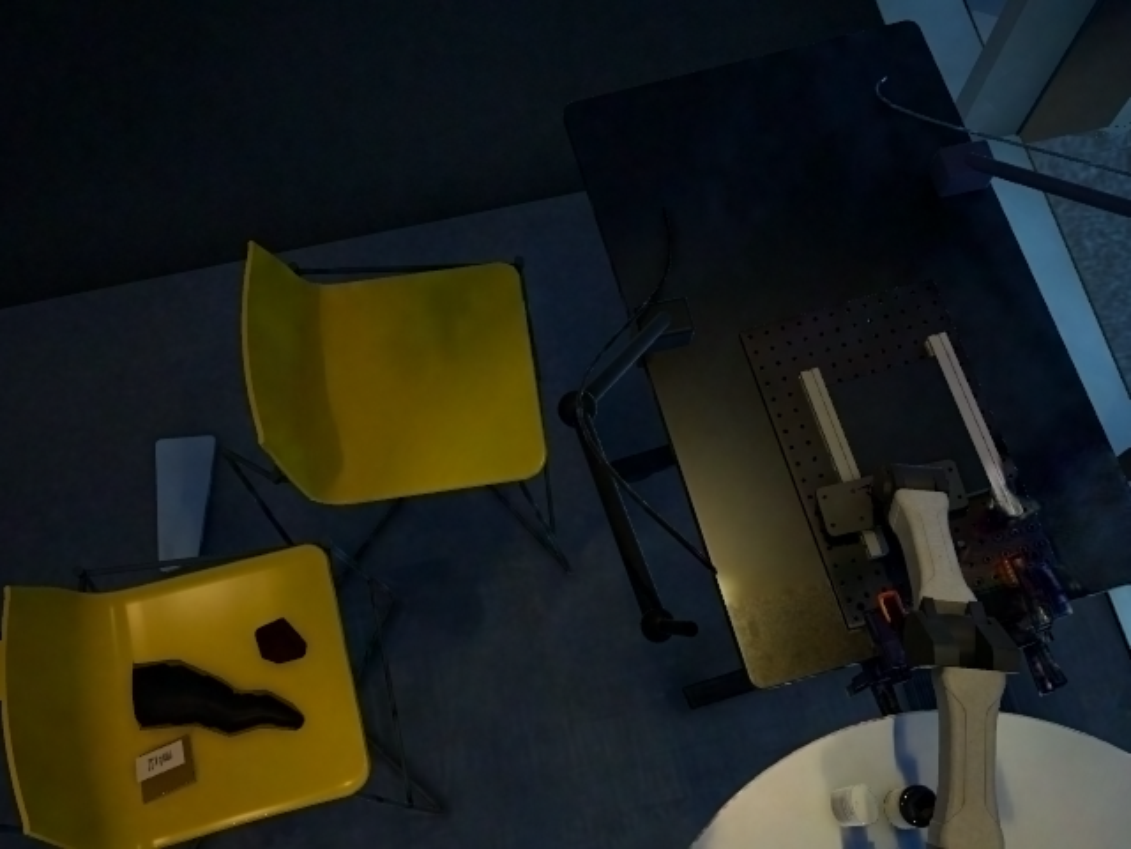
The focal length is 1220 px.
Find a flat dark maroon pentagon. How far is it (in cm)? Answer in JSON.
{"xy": [283, 642], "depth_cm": 196.9}
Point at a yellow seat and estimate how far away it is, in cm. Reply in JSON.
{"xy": [453, 393], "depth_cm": 212.7}
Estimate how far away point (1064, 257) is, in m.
2.996
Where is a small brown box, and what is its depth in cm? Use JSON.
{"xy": [166, 775], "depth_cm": 187.8}
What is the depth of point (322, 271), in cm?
221.9
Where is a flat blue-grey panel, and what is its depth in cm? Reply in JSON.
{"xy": [188, 485], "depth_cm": 278.7}
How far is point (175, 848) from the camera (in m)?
2.534
